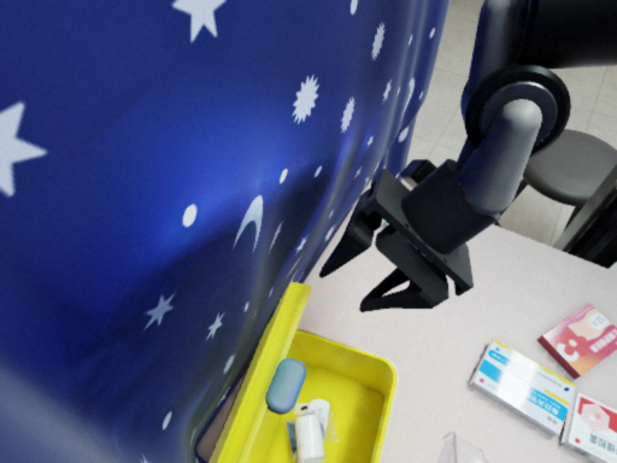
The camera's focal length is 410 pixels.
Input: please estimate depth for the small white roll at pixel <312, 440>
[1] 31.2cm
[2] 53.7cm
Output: 2
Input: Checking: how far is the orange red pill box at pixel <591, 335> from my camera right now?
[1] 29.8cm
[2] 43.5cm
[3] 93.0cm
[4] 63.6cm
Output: 4
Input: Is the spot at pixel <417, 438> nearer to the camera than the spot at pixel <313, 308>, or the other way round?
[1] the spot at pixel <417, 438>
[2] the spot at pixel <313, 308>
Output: 1
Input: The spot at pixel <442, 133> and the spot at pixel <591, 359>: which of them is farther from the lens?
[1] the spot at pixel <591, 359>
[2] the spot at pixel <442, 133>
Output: 2
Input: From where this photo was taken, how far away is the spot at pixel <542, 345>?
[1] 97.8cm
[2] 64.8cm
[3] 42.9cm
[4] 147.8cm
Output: 2
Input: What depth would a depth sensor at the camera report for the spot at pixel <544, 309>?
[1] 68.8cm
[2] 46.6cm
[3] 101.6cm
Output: 1
